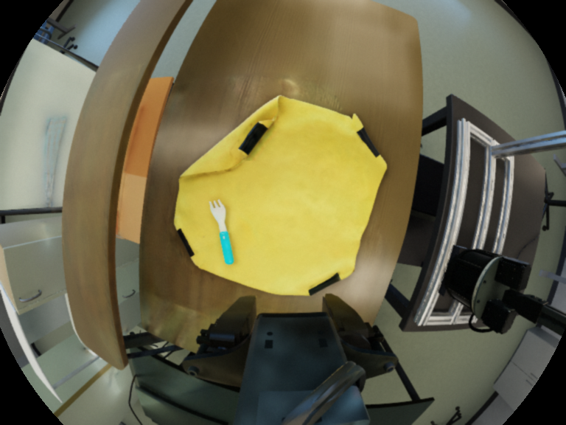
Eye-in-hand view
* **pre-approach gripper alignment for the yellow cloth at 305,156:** Right 2.8 cm and up 13.0 cm.
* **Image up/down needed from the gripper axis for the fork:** Up.
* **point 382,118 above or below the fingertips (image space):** Above.
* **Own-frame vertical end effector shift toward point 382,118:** Up.
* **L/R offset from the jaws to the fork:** Left 9.0 cm.
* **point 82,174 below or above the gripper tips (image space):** Above.
